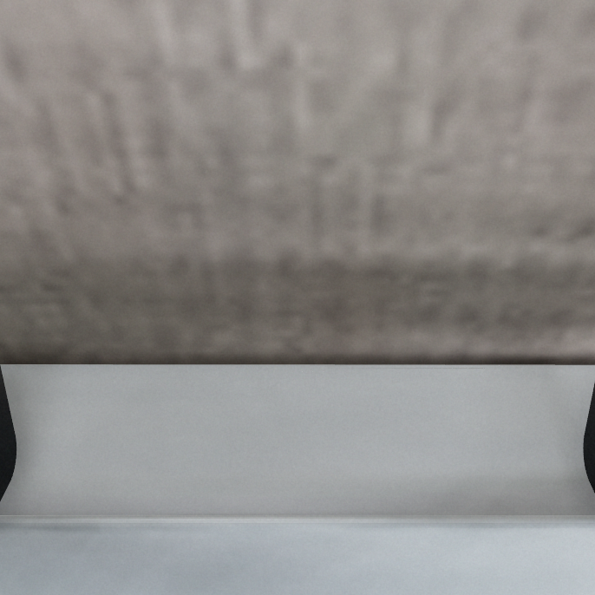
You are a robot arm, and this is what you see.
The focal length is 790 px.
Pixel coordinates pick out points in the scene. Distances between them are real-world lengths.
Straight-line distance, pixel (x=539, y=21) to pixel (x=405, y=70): 17 mm.
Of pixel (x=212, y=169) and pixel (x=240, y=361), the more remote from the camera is pixel (x=240, y=361).
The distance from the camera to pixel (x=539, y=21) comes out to 93 mm.
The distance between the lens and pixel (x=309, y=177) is 113 mm.
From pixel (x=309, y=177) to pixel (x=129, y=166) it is 25 mm.
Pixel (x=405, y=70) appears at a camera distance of 99 mm.
